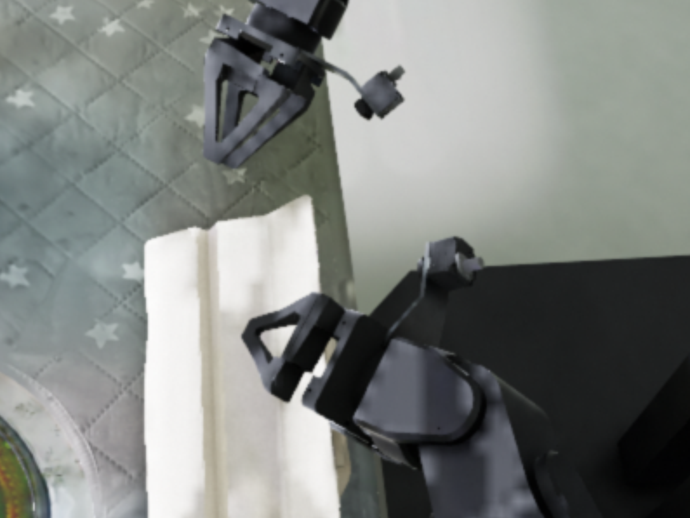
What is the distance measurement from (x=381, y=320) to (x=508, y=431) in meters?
0.713

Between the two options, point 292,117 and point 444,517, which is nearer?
point 444,517

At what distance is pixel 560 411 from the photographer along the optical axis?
127.2cm

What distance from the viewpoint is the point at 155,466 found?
777 millimetres

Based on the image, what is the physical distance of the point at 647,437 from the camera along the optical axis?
116.7 cm

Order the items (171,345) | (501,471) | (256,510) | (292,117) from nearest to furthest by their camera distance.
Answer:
(501,471)
(256,510)
(171,345)
(292,117)

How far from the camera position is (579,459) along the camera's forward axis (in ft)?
4.088

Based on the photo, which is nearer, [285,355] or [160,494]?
[285,355]

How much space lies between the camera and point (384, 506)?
4.005 feet

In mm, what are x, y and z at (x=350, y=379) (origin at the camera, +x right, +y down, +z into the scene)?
(3, 72, 682)

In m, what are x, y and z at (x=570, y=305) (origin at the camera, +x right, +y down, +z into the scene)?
(0.266, 0.054, 1.339)

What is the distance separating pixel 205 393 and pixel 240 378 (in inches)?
1.05

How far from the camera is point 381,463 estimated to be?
1.230m

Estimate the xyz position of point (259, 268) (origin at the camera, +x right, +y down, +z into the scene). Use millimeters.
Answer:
(-63, 7, 849)

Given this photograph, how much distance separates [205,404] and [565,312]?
642 mm

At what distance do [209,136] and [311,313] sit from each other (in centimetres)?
22.3

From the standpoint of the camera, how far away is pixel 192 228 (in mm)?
867

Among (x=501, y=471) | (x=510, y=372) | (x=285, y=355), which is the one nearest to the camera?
(x=501, y=471)

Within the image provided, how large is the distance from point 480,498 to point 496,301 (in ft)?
2.474

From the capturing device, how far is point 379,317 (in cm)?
131.3

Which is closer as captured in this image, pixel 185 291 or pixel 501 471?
pixel 501 471

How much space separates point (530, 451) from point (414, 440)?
0.065 metres

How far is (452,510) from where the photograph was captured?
0.599m
